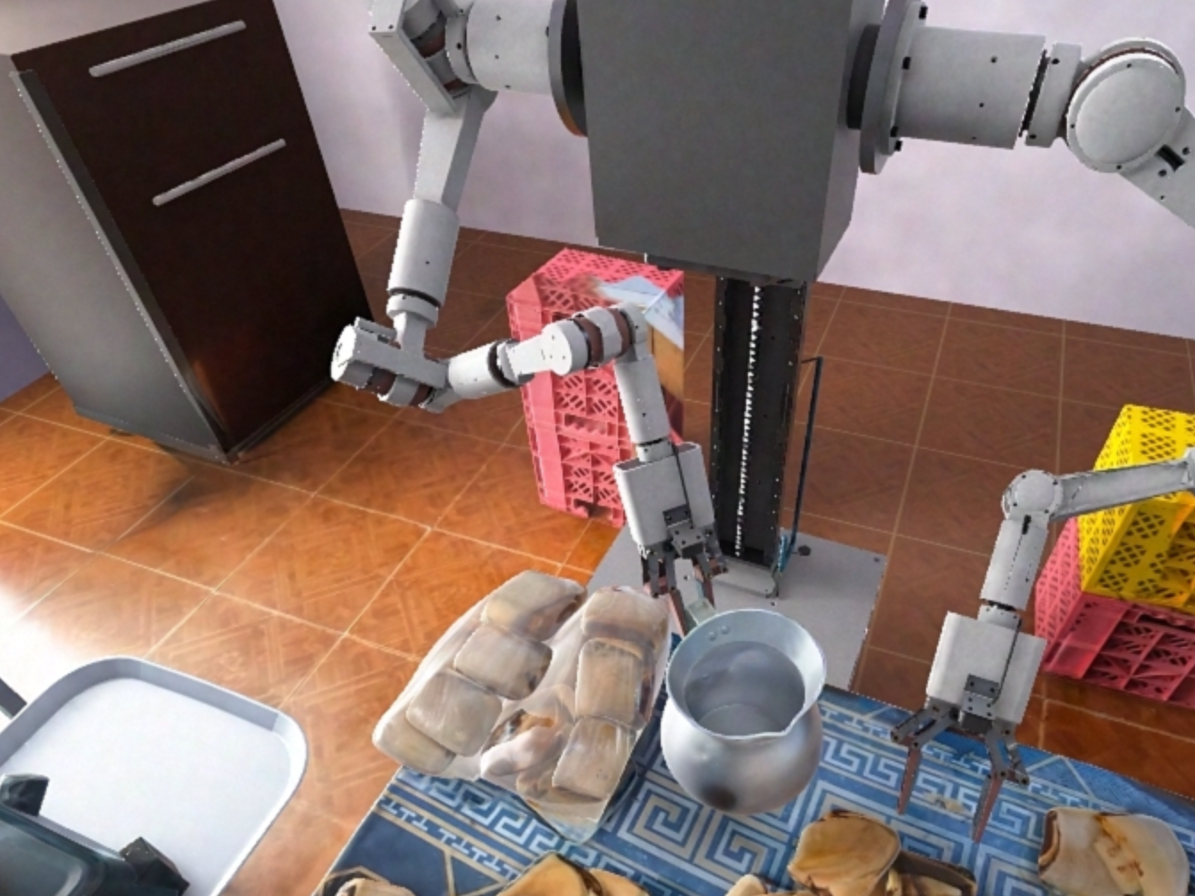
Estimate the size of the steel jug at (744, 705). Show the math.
Actual size ≈ 20.4 cm
Edges: (734, 813), (754, 609)
Size in pixels = √((754 − 734)² + (813 − 609)²) = 205 px
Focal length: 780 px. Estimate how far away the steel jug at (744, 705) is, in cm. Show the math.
Depth = focal length × actual size ÷ size in pixels = 780 × 20.4 ÷ 205 = 77.6 cm
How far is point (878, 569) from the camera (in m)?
1.617
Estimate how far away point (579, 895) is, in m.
0.797
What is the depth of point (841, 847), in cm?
82.1
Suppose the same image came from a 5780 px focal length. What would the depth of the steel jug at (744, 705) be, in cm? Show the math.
Depth = focal length × actual size ÷ size in pixels = 5780 × 20.4 ÷ 205 = 575.2 cm
